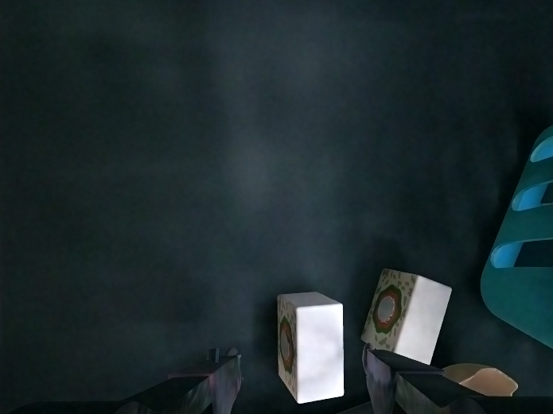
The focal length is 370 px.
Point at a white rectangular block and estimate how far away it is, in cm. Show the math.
Pixel: (317, 375)
Endpoints: (309, 292), (311, 401)
Span in pixels = sqrt((311 - 309)^2 + (401 - 292)^2) = 109 px
True span ≈ 4.3 cm
Distance from the camera = focal length * true span / span in pixels = 370 * 4.3 / 109 = 14.6 cm
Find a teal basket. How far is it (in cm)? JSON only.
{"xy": [523, 297], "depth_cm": 16.1}
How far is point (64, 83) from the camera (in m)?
0.14
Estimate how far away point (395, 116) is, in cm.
18.4
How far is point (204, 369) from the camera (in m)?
0.11
